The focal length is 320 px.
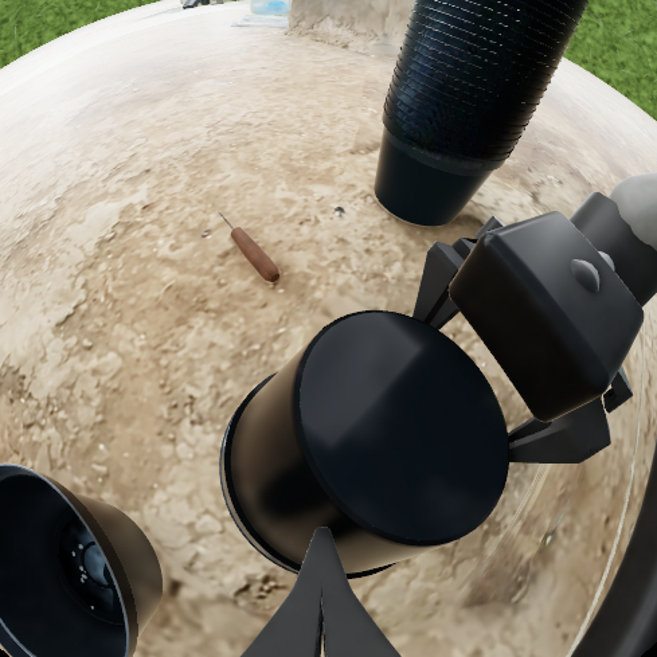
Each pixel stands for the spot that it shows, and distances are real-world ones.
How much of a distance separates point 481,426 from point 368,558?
7.7 centimetres

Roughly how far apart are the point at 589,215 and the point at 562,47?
0.191m

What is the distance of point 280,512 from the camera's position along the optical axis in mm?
118

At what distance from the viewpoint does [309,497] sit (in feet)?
0.330

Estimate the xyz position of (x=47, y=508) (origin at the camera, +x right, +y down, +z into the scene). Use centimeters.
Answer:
(-21.7, 14.6, 15.8)

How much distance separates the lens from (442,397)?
0.451ft

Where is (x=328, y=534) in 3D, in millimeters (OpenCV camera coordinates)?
(0, 70, 95)

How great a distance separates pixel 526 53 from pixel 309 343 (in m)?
0.258

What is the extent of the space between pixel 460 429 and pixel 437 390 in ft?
0.068

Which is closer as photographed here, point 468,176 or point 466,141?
point 466,141

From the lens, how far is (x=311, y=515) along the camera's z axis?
0.103 metres

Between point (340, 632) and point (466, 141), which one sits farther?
point (466, 141)

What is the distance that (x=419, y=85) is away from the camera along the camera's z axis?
0.685 feet

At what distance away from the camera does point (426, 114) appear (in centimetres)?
22.3

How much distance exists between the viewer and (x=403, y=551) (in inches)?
3.78

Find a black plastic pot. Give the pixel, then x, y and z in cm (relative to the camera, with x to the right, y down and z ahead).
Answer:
(415, 466), at (3.2, 5.2, 11.1)

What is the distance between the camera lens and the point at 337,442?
4.19 inches

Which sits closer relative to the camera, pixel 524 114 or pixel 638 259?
pixel 638 259
